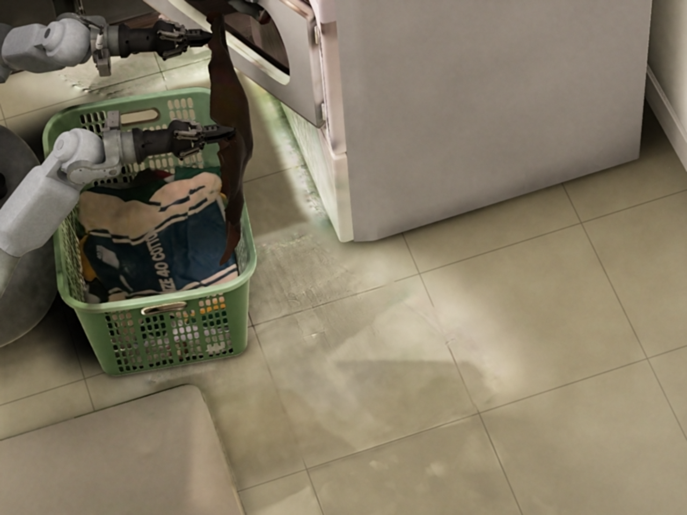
Input: If you stretched a string from the green laundry basket at pixel [95, 325] straight to the mixed laundry at pixel [140, 176], how long would it be? I need it in feet.
Output: 1.7 ft
Input: I want the one farther from the camera, the dark brown garment at pixel [236, 148] or the mixed laundry at pixel [140, 176].
Output: The mixed laundry
Input: Let me check the distance from the dark brown garment at pixel [236, 148] to point [237, 60]. I need it in feet.
Output: 1.6 ft
Input: What's the distance between point [17, 470] and point [65, 380]? I need it in feet.
Output: 0.8 ft
Input: What's the distance to the green laundry basket at pixel [95, 325] from the camera position? I need it in feet.
Output: 15.6 ft
Input: distance camera point [33, 119]
I need it in feet.
Output: 17.7 ft
Input: What's the distance between point [547, 104] and point [636, 22]? I need it in feet.
Output: 0.9 ft
Input: How far off is point [237, 60] from whoever took this picture? I need it in feet.
Output: 16.2 ft
